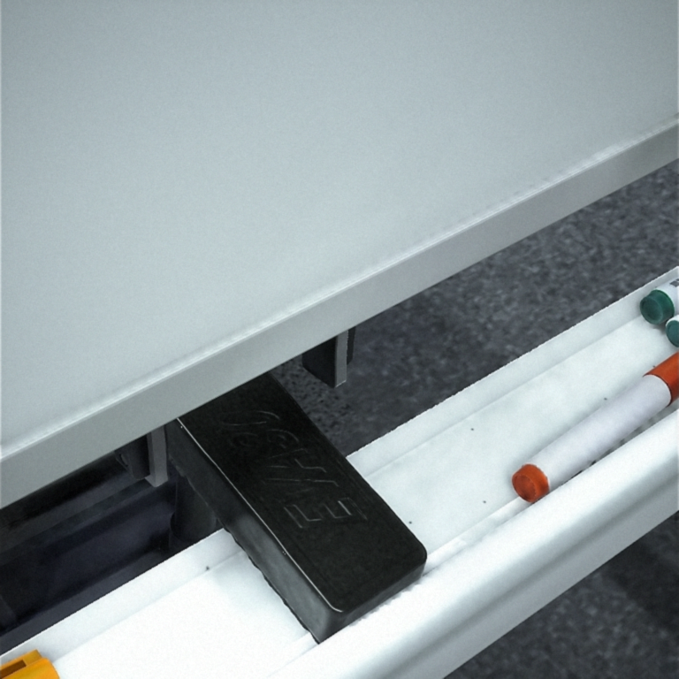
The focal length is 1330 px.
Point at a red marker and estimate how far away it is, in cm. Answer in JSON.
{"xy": [568, 446], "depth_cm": 59.2}
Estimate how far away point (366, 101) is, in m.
0.302
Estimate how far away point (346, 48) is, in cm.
28.6
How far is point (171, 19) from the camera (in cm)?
24.8
